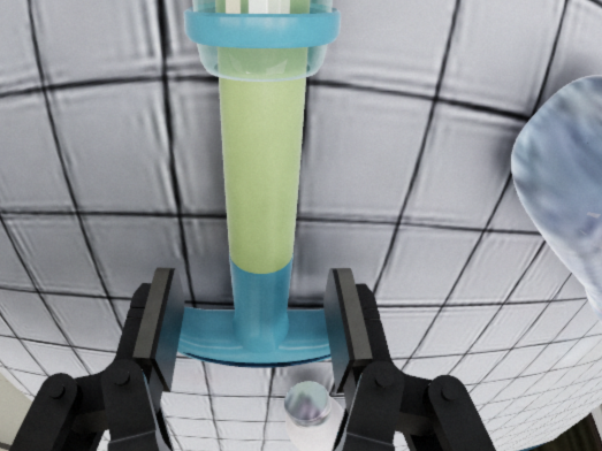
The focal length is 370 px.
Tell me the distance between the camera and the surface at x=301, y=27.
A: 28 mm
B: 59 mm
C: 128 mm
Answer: B
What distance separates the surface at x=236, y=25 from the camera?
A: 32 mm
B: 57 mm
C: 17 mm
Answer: B
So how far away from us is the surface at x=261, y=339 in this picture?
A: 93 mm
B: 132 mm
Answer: B
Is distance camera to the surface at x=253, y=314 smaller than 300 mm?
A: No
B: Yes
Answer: B
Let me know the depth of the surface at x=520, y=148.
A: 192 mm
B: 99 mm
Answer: B
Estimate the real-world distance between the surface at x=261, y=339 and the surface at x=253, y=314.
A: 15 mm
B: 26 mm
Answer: A
